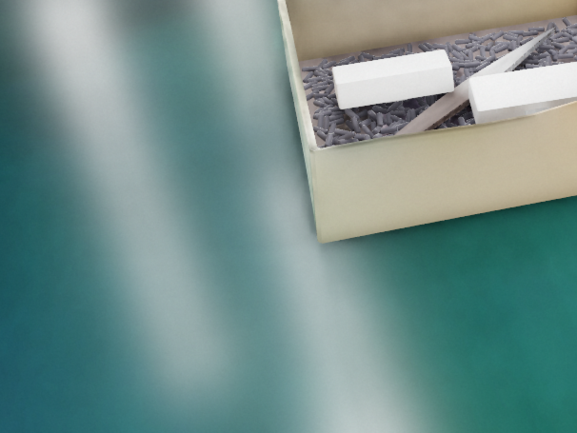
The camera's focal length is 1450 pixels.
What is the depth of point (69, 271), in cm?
55.2
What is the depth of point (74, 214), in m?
0.577
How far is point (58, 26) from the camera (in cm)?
68.7
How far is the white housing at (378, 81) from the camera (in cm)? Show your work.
Real size: about 4.8 cm
Endpoints: (335, 88), (452, 70)
Size in the image = sqrt((452 - 335)^2 + (88 - 70)^2) = 118 px
Depth = focal length * real size / size in the image = 1450 * 4.8 / 118 = 59.0 cm
